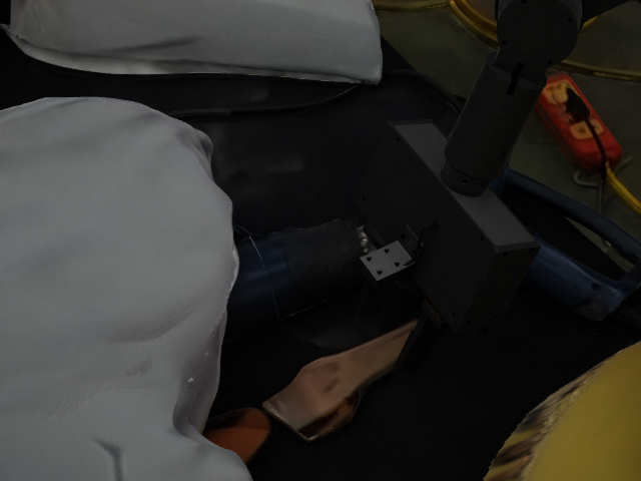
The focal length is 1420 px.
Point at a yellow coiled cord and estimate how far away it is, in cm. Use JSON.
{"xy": [457, 7], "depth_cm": 204.0}
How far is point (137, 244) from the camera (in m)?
1.179
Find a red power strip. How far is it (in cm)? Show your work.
Pixel: (568, 97)
Endpoints: (560, 135), (595, 112)
Apparent span = sqrt((595 - 560)^2 + (135 - 112)^2) = 42 px
Physical span ≈ 5.5 cm
Depth = focal length * physical span / apparent span = 1420 * 5.5 / 42 = 186.0 cm
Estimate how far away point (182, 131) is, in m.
1.207
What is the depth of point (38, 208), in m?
1.189
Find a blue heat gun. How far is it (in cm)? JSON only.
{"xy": [548, 263], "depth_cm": 120.8}
